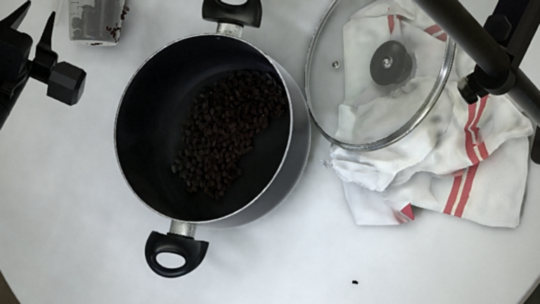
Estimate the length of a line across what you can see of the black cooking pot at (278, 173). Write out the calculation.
Actual size ≈ 25.7 cm
Edge pixels: (117, 160), (306, 105)
Size in the image = √((306 − 117)² + (160 − 105)²) = 197 px
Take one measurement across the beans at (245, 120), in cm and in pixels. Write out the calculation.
Actual size ≈ 4.3 cm
Edge pixels: (232, 133), (256, 111)
Size in the image = √((256 − 232)² + (133 − 111)²) = 33 px
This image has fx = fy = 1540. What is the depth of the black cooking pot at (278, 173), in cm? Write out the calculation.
Distance from the camera = focal length × actual size / size in the image = 1540 × 25.7 / 197 = 200.9 cm
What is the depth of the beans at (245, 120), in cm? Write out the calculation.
Distance from the camera = focal length × actual size / size in the image = 1540 × 4.3 / 33 = 200.7 cm
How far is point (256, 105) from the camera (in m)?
2.03
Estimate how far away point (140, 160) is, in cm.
203.7
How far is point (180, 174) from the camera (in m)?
2.05
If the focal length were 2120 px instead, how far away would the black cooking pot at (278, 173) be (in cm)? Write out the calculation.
Distance from the camera = focal length × actual size / size in the image = 2120 × 25.7 / 197 = 276.6 cm
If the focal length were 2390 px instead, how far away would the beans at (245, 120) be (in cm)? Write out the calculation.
Distance from the camera = focal length × actual size / size in the image = 2390 × 4.3 / 33 = 311.4 cm
